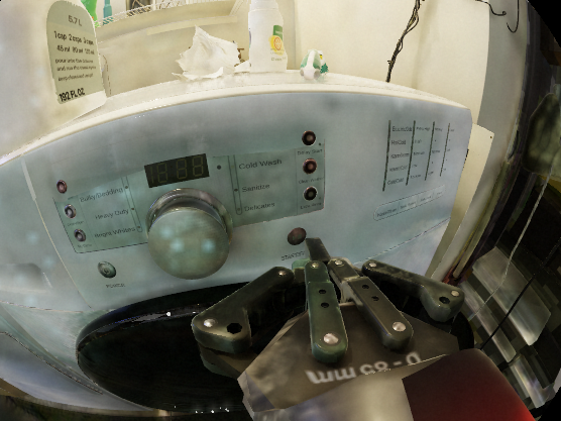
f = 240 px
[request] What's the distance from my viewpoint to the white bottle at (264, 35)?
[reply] Maybe 0.449 m.
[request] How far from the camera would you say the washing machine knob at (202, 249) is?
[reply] Somewhere near 0.130 m.
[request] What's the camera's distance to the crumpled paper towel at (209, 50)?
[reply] It's 0.494 m away.
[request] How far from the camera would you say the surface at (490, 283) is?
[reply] The camera is 0.446 m from the surface at (490, 283).
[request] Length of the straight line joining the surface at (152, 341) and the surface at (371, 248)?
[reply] Roughly 0.224 m.
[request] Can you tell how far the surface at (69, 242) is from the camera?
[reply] It's about 0.127 m away.
